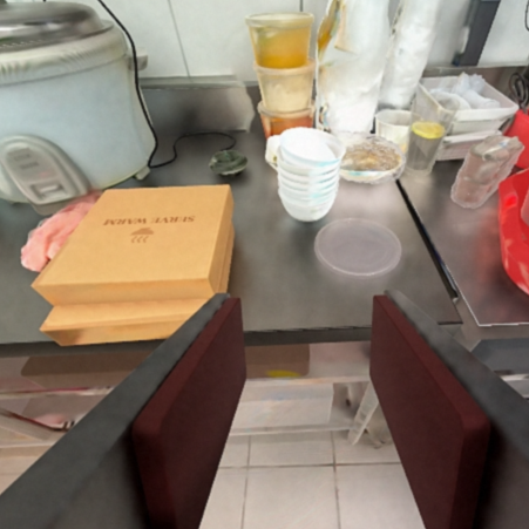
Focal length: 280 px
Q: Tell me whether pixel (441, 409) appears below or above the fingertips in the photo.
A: Below.
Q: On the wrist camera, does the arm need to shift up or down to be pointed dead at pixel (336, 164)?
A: Up.
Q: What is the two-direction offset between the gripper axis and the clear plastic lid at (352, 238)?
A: Right 0.085 metres, down 0.037 metres.
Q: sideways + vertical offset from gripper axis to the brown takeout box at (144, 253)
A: Left 0.205 metres, down 0.036 metres.
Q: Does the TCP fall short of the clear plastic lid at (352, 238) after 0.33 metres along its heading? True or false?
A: True.
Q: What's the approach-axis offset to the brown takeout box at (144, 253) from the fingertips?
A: Approx. 0.289 metres.
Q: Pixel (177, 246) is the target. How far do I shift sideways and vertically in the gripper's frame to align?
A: Left 0.167 metres, down 0.029 metres.
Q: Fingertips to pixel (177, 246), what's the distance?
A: Approx. 0.344 metres.
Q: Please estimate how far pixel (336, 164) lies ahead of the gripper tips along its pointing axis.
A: Approx. 0.411 metres.
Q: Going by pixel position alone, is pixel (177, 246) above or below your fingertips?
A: Above.
